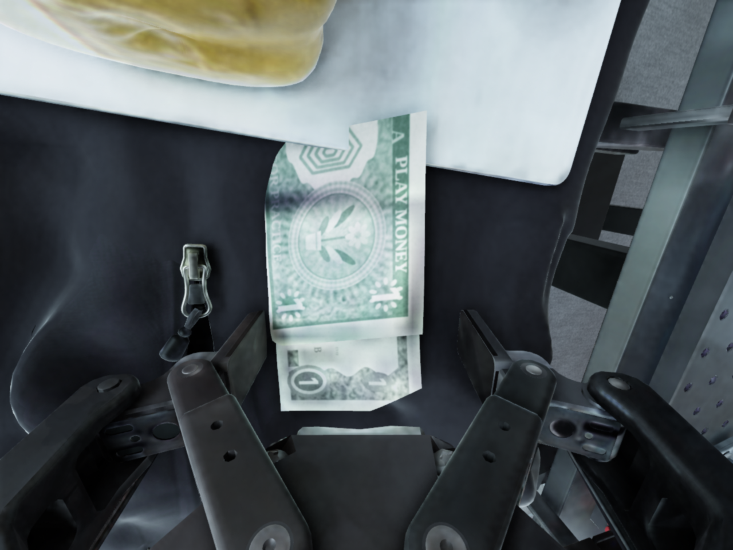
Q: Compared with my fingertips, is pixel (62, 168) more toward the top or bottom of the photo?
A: Top
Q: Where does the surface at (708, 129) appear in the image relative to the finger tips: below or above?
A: Above
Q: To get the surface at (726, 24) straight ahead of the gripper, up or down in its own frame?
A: Up
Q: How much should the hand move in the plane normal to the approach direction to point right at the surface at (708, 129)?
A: 15.8 cm right / 8.4 cm up
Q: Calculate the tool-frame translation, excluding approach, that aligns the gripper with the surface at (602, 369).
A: 14.9 cm right / 5.2 cm down
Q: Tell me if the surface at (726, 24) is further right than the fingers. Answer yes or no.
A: Yes
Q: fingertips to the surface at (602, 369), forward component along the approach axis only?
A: 2.5 cm
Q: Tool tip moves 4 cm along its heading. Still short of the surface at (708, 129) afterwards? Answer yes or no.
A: No
